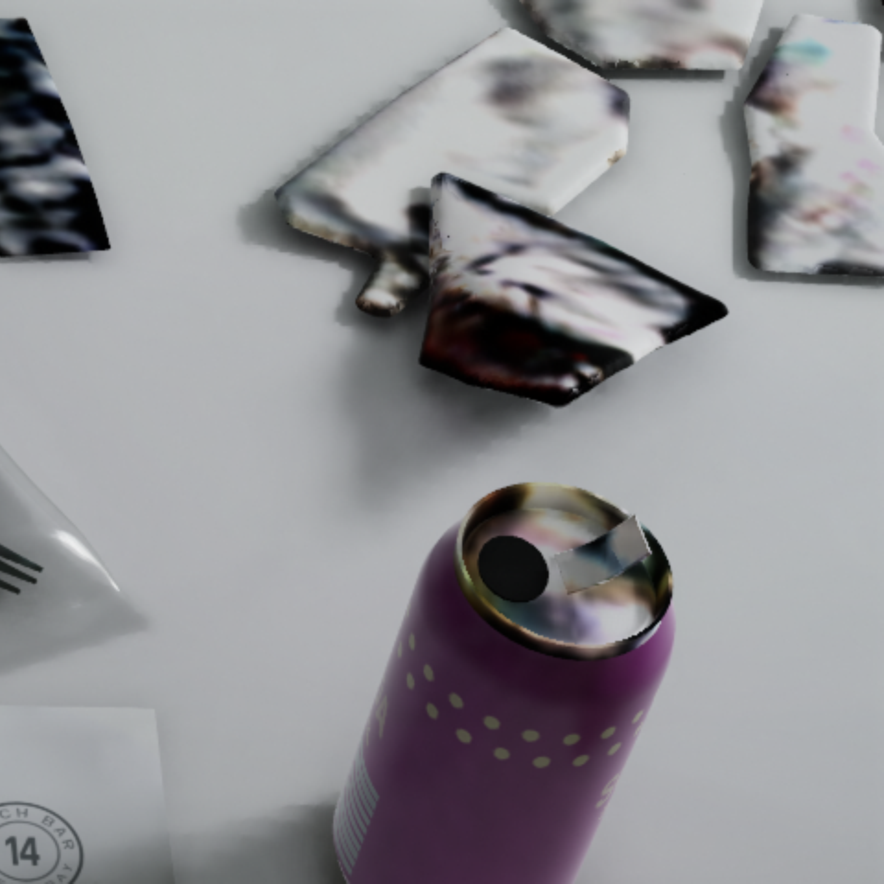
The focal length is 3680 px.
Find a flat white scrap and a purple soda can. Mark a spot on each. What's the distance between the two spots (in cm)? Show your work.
Flat white scrap: pixel (511, 81), depth ≈ 120.6 cm
Purple soda can: pixel (488, 691), depth ≈ 88.4 cm
Offset across the image ≈ 18.0 cm
Depth offset = 120.6 - 88.4 = 32.2 cm
Total distance = √(offset across the image² + depth offset²) = √(18.0² + 32.2²) = 36.9 cm
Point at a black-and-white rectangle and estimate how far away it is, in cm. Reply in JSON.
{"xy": [19, 179], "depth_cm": 113.1}
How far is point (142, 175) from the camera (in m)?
1.150
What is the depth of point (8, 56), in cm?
117.1
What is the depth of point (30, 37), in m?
1.180
